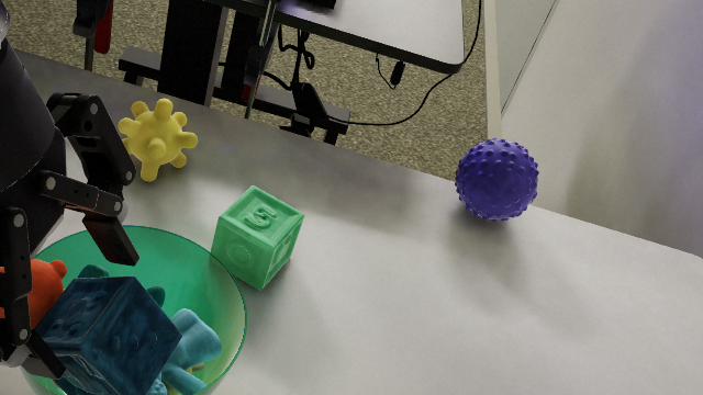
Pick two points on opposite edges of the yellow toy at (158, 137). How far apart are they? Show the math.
True size: about 6.8 cm
Opposite edges: (139, 101), (174, 166)
Apparent size = sqrt((174 - 139)^2 + (166 - 101)^2) = 74 px
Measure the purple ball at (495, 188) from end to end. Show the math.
True size: about 8.5 cm
Opposite edges: (492, 221), (500, 139)
Apparent size = sqrt((500 - 492)^2 + (221 - 139)^2) = 82 px
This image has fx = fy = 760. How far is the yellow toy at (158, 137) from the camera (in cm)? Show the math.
Distance from the camera = focal length * true size / apparent size = 760 * 6.8 / 74 = 69.8 cm
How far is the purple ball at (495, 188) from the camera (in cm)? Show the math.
Distance from the camera = focal length * true size / apparent size = 760 * 8.5 / 82 = 78.8 cm
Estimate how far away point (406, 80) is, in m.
2.22
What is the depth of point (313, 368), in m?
0.60
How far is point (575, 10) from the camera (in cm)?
174.0
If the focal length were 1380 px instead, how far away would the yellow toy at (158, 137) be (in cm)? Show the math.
Distance from the camera = focal length * true size / apparent size = 1380 * 6.8 / 74 = 126.8 cm
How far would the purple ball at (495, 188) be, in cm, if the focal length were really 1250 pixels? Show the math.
Distance from the camera = focal length * true size / apparent size = 1250 * 8.5 / 82 = 129.6 cm
